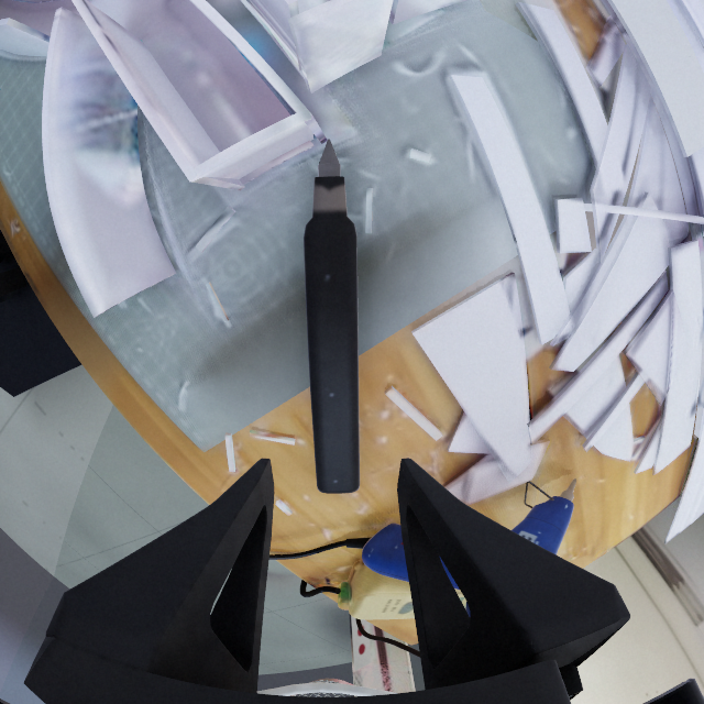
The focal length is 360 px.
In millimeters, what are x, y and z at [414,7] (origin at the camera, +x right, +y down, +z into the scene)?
(26, -144, 97)

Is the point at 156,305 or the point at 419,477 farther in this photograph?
the point at 156,305

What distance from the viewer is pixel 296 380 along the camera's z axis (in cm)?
17.2

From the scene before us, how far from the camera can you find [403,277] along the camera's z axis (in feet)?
0.508

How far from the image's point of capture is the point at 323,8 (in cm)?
6.6

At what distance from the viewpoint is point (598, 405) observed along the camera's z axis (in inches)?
7.46

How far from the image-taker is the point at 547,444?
0.198 meters

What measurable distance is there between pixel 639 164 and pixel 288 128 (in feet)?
0.606

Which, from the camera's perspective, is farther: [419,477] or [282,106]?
[282,106]

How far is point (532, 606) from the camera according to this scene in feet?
0.120

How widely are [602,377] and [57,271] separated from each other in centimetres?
31.8

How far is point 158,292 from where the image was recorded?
0.493 ft

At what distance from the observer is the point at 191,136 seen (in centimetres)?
9.6

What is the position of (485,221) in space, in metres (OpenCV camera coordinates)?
(0.060, -0.059, 0.146)

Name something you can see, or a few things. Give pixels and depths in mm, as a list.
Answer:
- white offcut (637, 254): 146 mm
- white foam structure (176, 81): 110 mm

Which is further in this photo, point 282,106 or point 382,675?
point 382,675

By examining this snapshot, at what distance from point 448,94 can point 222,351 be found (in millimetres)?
158

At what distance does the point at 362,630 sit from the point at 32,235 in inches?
15.47
